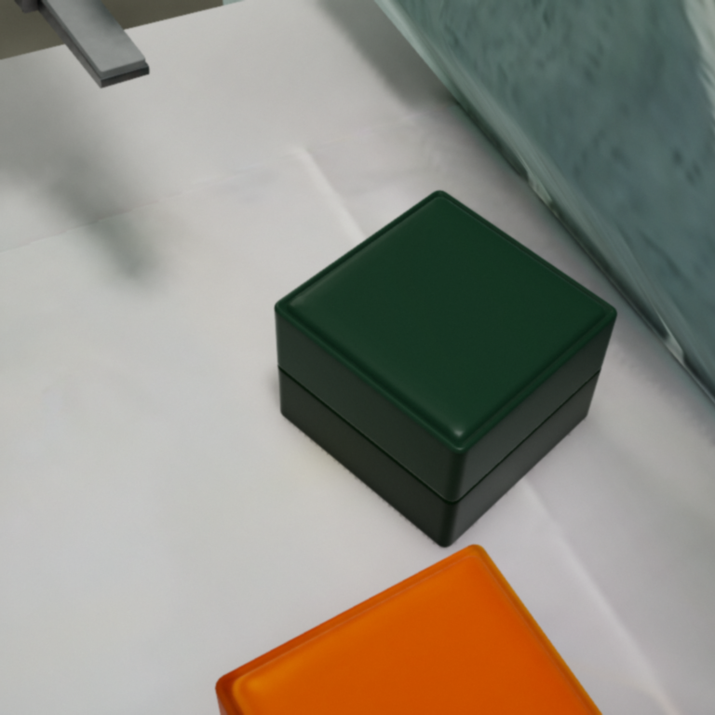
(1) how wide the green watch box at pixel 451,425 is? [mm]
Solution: It measures about 128 millimetres.
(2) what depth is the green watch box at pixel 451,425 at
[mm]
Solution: The camera is 434 millimetres from the green watch box at pixel 451,425.
